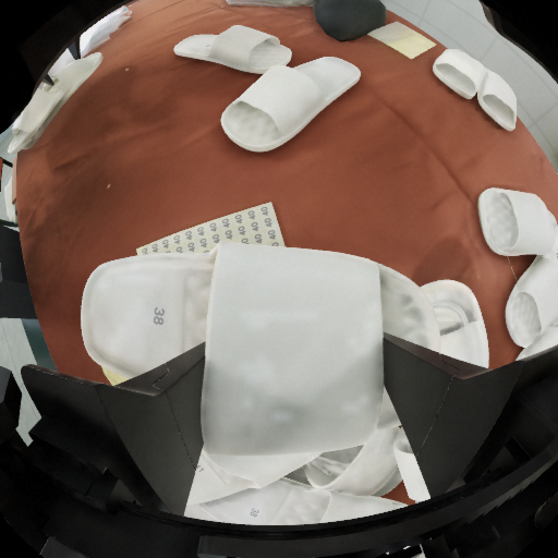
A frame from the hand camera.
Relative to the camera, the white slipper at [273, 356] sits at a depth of 3.3 inches.
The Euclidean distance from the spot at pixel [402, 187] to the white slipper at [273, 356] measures 10.9 inches.
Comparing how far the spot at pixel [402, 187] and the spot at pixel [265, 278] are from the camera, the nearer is the spot at pixel [265, 278].
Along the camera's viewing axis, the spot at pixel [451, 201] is 10.5 inches out.
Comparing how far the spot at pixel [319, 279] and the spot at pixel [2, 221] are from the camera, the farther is the spot at pixel [2, 221].
